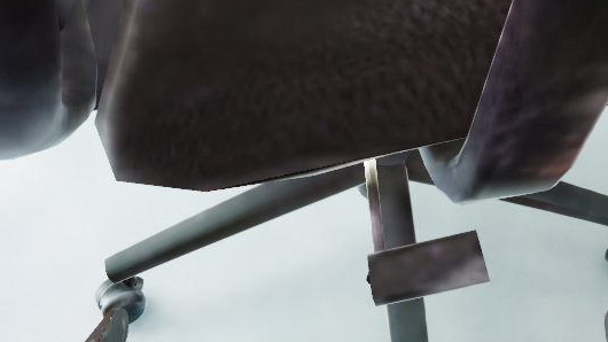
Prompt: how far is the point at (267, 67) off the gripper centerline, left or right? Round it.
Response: 5 centimetres left.

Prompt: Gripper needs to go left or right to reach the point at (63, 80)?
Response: Left.

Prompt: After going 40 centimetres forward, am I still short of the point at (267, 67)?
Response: No.

